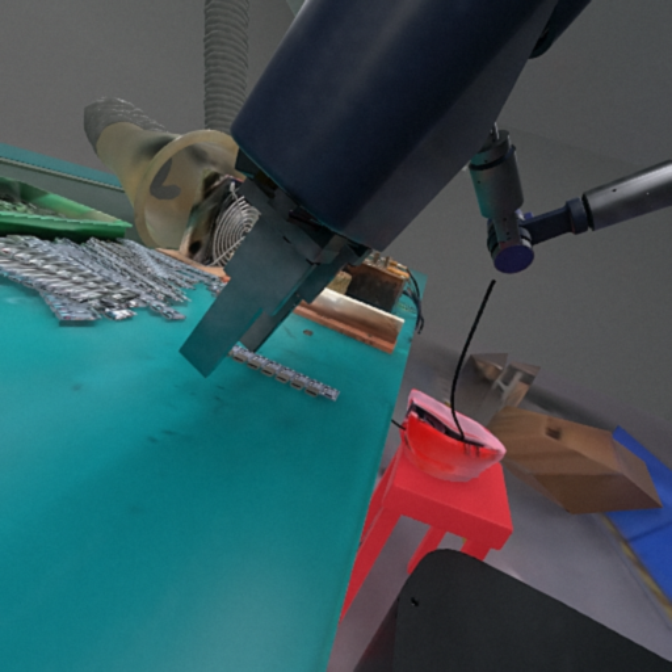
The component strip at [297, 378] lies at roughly 229 mm from the camera.
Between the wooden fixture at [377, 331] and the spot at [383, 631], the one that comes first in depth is the wooden fixture at [377, 331].
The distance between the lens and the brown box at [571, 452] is 1565 mm.
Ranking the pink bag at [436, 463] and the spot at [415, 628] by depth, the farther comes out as the pink bag at [436, 463].
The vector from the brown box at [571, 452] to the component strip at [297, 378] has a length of 1827 mm.
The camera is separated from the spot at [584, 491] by 1477 mm.
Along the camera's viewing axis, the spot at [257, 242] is 140 mm out.
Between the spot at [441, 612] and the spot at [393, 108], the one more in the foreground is the spot at [393, 108].
